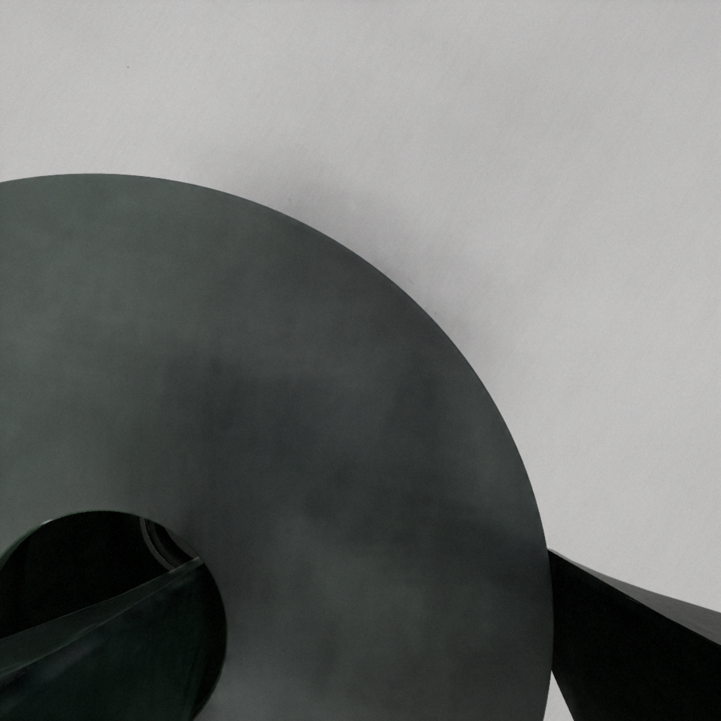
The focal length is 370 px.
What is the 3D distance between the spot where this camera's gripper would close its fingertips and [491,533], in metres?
0.031

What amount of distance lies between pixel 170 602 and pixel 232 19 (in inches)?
11.11

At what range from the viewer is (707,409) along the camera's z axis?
0.224m

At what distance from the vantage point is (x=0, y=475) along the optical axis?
8.0cm

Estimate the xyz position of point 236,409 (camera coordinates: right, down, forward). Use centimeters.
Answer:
(-2.7, 1.1, 8.1)

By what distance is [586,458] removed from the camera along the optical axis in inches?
8.73

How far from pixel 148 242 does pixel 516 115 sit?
0.748 ft

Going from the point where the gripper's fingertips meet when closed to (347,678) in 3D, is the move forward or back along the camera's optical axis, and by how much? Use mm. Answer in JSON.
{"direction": "back", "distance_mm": 17}

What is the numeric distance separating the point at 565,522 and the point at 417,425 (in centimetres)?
19.6

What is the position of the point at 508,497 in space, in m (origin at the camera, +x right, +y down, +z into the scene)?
(0.033, 0.031, 0.083)

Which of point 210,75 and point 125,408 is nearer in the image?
point 125,408

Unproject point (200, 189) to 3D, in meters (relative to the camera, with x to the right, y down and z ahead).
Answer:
(-0.035, -0.037, 0.080)

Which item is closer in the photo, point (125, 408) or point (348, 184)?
point (125, 408)

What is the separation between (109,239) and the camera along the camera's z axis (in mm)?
80

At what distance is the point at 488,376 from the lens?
21.9 centimetres

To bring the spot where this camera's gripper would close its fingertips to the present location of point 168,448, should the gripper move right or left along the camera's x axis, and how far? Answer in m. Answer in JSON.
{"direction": "left", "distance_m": 0.047}

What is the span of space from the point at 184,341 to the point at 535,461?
0.689ft

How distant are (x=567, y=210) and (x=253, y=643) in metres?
0.251

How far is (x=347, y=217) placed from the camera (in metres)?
0.216

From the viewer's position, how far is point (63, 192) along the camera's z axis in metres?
0.080

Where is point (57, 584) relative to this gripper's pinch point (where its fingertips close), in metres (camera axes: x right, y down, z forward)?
(-0.097, 0.019, 0.014)

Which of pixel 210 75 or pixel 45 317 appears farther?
pixel 210 75

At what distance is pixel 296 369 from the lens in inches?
3.20

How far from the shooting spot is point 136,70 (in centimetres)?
21.1

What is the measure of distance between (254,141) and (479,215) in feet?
0.449
